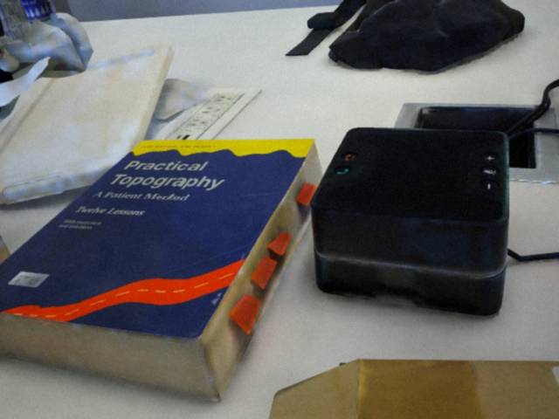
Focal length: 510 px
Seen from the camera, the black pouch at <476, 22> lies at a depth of 68.4 centimeters.
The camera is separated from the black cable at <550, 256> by 35.3 centimeters.
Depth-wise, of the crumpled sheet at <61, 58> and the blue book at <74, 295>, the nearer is the blue book.
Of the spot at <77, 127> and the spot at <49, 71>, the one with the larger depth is the spot at <77, 127>.
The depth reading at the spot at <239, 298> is 31.7 centimeters.
